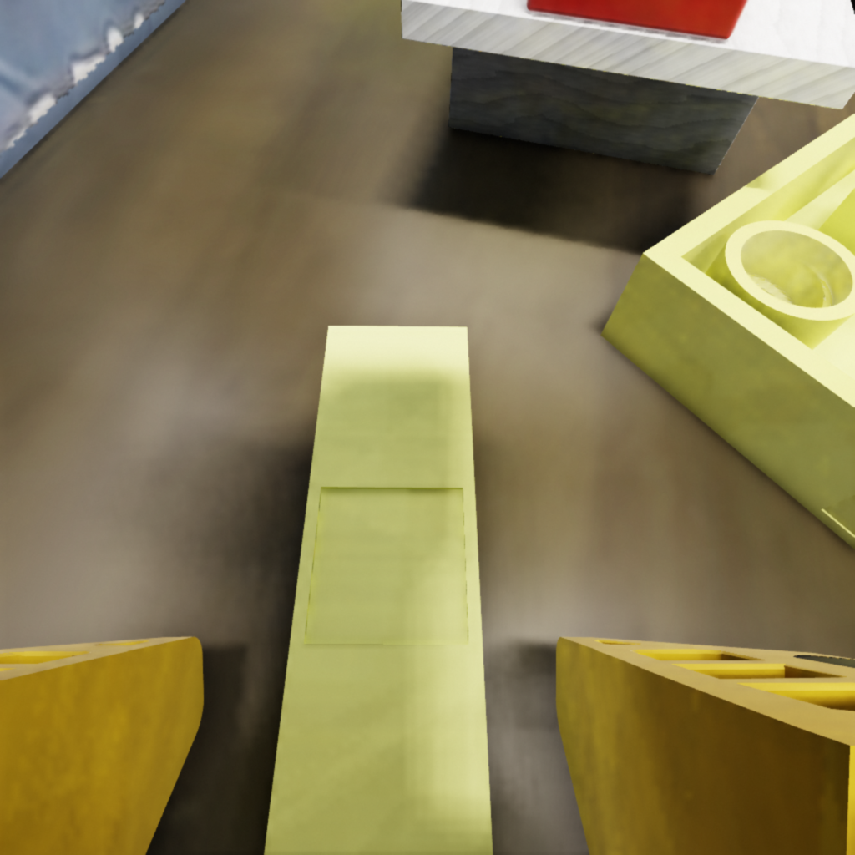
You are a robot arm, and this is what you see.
(1) The spot at pixel x=786, y=48 — how much sideways and how much up or down to line up? Measure in centimeters. Format: JSON Count left and up as positive.
Solution: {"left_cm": -8.3, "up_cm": 11.7}
(2) Give the up/down error between the gripper's forward axis and the spot at pixel x=392, y=95, measured in the wrist camera view. Measure in centimeters. Format: JSON Positive means up.
Solution: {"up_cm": 16.7}
(3) Vertically, in the tool's frame, how far is it from the tool tip's line to the spot at pixel x=649, y=289? Measure in centimeters. Format: JSON Use signs: + is up.
Solution: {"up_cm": 7.1}
